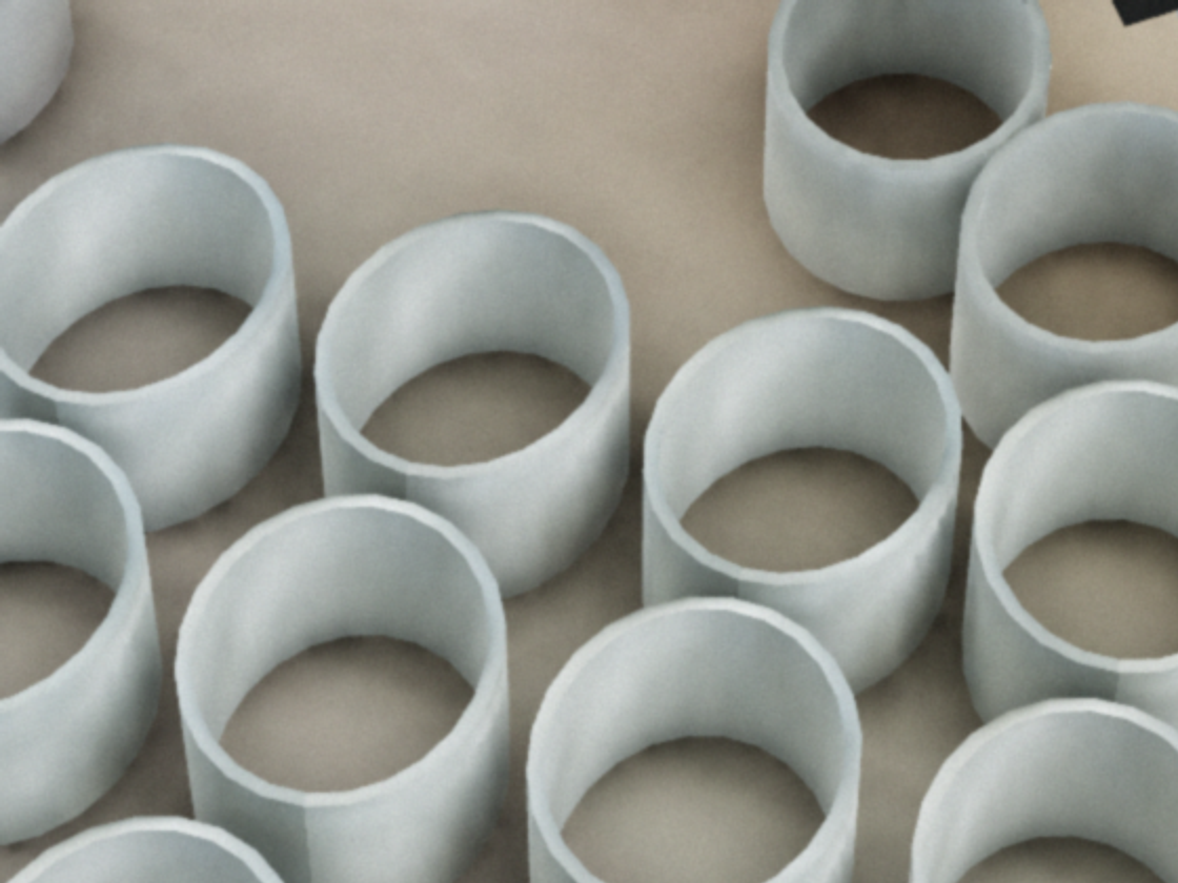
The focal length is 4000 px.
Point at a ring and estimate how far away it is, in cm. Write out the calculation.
Position in the image: (861, 379)
Edge pixels: (643, 481), (954, 511)
Apparent span = sqrt((954 - 643)^2 + (511 - 481)^2) = 312 px
Physical span: about 2.8 cm
Depth = focal length * physical span / apparent span = 4000 * 2.8 / 312 = 35.9 cm
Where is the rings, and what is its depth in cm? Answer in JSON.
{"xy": [358, 879], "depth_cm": 33.7}
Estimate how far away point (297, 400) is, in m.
0.38
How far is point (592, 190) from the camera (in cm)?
40.2
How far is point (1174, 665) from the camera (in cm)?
34.1
